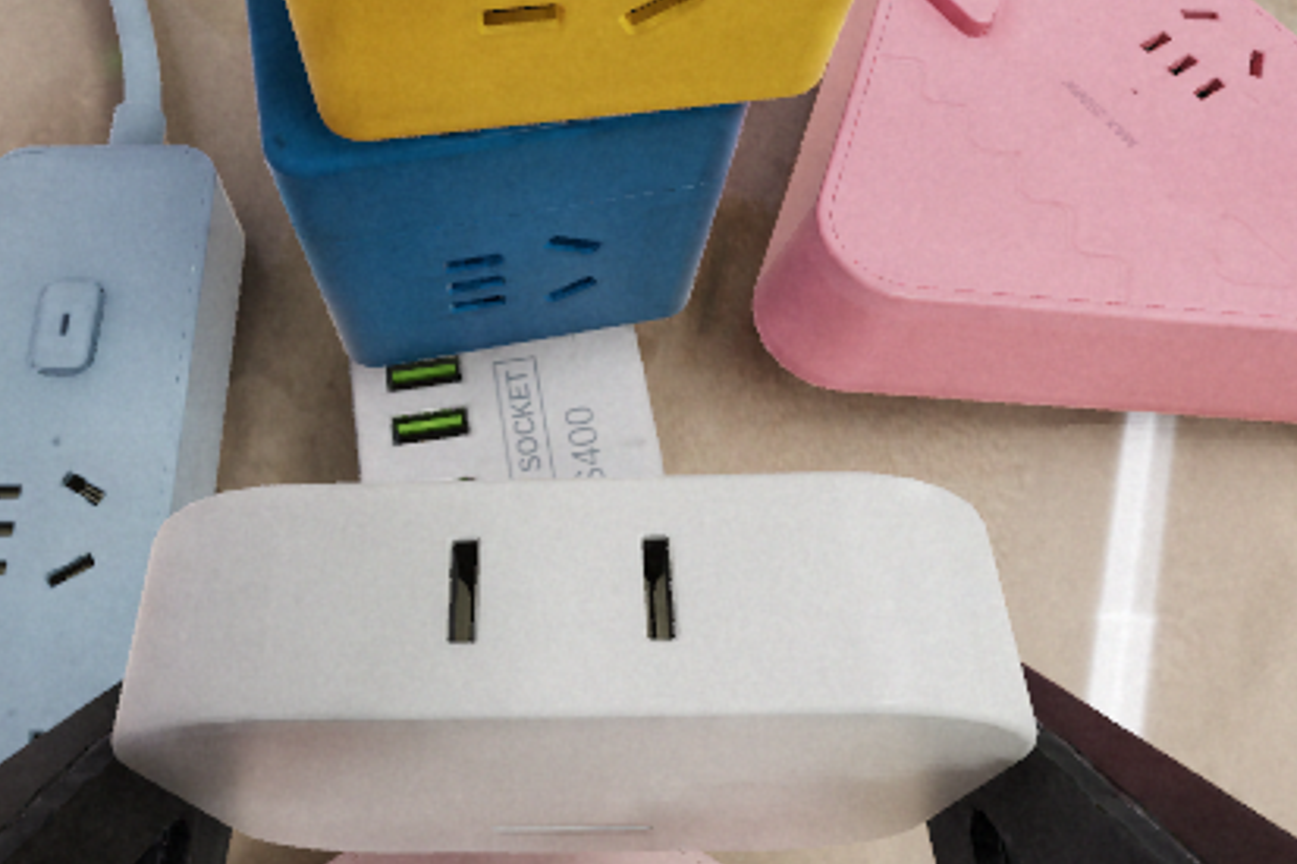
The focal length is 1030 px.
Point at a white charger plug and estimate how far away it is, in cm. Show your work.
Pixel: (478, 623)
Opposite edges: (126, 676), (1017, 655)
Apparent size = √((1017 - 126)² + (676 - 655)²) = 891 px
Actual size ≈ 5.8 cm
Distance = focal length × actual size / apparent size = 1030 × 5.8 / 891 = 6.7 cm
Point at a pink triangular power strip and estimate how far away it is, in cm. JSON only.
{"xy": [1006, 180], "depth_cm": 16.9}
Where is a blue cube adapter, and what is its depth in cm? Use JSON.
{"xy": [412, 208], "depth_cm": 12.9}
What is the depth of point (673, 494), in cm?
7.0
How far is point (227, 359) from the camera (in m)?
0.202
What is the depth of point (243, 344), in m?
0.210
